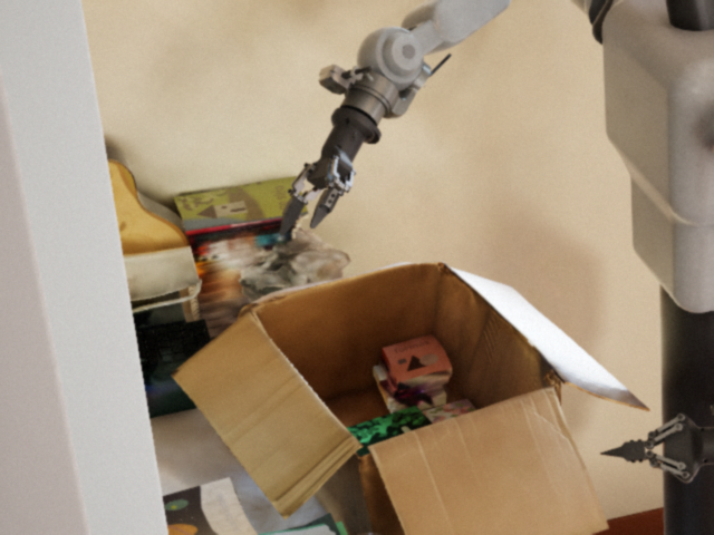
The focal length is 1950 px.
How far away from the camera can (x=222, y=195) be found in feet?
10.53

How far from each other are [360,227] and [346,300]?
391 millimetres

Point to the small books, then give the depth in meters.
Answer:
(413, 367), 2.964 meters

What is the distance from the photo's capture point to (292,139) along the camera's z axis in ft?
10.61

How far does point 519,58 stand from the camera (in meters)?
3.27

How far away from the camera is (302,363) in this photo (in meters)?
2.97

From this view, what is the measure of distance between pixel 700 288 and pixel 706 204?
157 mm

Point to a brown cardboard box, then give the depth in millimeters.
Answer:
(295, 343), 2955 millimeters

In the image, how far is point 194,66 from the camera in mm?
3133

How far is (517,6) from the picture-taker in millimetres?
3224

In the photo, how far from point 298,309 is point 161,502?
1679 millimetres

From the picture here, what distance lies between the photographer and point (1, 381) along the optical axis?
0.97m

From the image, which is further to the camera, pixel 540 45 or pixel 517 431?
pixel 540 45

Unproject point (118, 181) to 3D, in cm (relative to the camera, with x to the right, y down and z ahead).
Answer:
(-37.3, -13.5, 305.7)

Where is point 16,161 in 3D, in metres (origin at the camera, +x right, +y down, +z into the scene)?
(-0.161, -0.050, 0.919)

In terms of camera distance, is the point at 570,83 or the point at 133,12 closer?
the point at 133,12

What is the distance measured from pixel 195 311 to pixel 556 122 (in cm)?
69.7

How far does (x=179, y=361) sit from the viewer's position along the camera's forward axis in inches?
120.98
